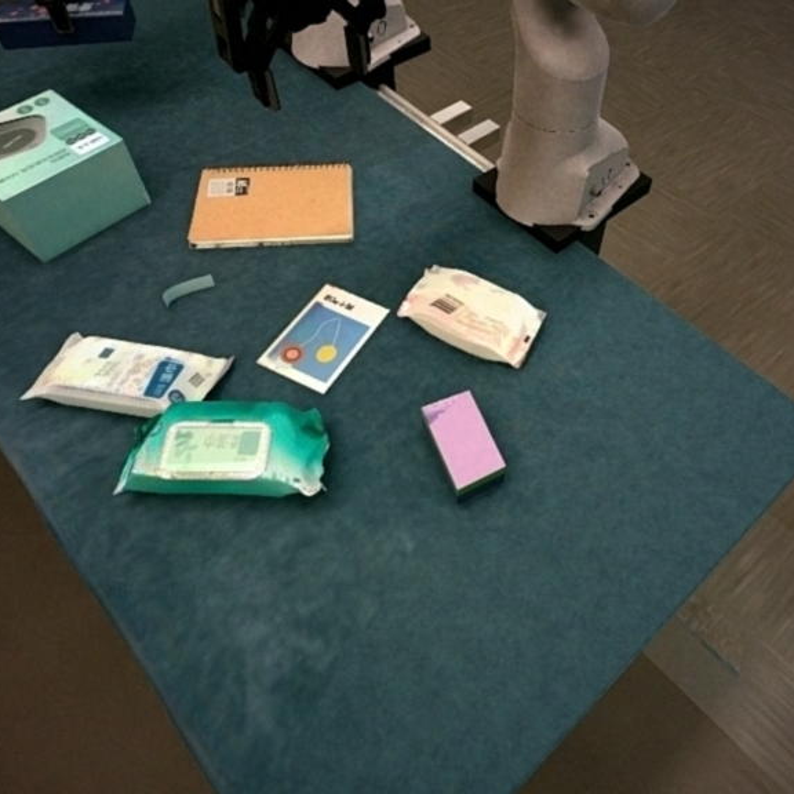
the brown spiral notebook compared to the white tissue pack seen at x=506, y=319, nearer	white tissue pack
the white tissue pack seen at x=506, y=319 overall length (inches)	6.5
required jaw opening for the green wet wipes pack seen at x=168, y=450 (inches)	3.8
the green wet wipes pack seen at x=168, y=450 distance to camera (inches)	26.7
